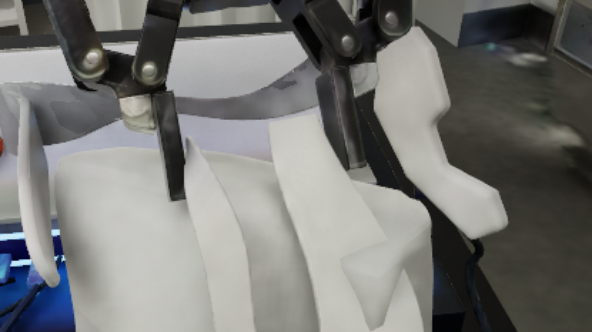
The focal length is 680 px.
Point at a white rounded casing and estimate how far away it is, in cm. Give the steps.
Pixel: (181, 318)
Opposite edges: (67, 267), (433, 267)
Size in pixels = 433 - 67 = 366 px
Physical size ≈ 15.0 cm
Depth = focal length × physical size / size in pixels = 680 × 15.0 / 366 = 27.9 cm
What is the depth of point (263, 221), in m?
0.242
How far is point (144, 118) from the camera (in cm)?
23.1
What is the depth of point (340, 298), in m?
0.220
